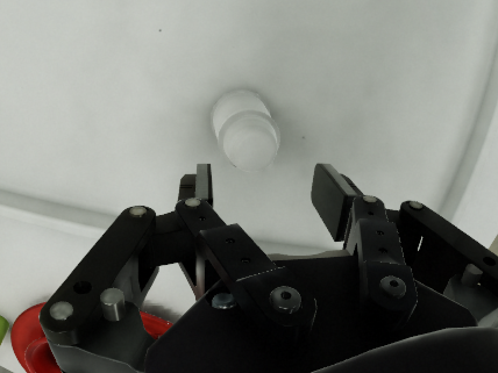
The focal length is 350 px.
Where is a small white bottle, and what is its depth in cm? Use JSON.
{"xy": [241, 116], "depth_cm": 21.1}
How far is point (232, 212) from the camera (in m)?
0.294
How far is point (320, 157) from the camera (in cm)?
27.8
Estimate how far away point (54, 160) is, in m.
0.274
